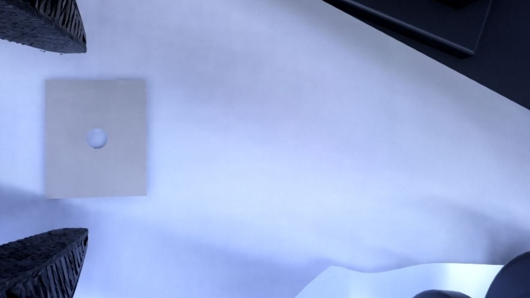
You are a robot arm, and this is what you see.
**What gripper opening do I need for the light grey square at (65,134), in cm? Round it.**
4 cm

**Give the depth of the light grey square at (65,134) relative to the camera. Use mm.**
212 mm

